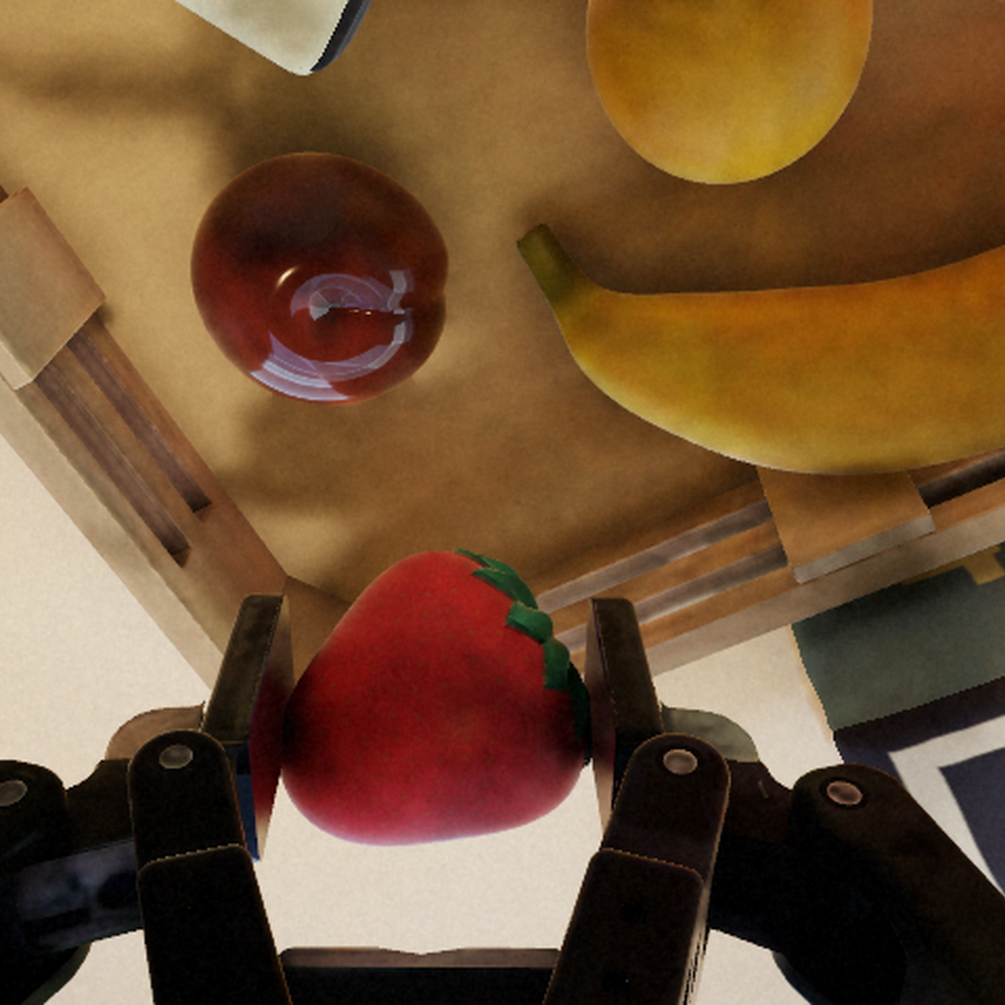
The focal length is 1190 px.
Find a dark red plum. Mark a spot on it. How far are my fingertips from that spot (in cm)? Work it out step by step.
Where the fingertips would meet: at (440, 642), depth ~ 19.2 cm
Dark red plum: at (359, 321), depth ~ 23.8 cm
Forward = object depth - fingertip depth = 23.8 - 19.2 = 4.6 cm
Right of the fingertips ~ -1.7 cm
Down from the fingertips ~ -5.9 cm
Distance = sqrt(forward**2 + right**2 + down**2) = sqrt(4.6**2 + (-1.7)**2 + (-5.9)**2) = 7.7 cm
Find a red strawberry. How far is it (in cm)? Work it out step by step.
Pixel: (396, 683)
Opposite edges: (285, 708), (585, 685)
Size in the image = sqrt((585 - 285)**2 + (708 - 685)**2) = 301 px
Physical size ~ 4.6 cm
Depth = focal length * physical size / size in the image = 1190 * 4.6 / 301 = 18.2 cm
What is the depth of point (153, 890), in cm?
11.8
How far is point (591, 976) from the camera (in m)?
0.11
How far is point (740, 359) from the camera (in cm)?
24.9
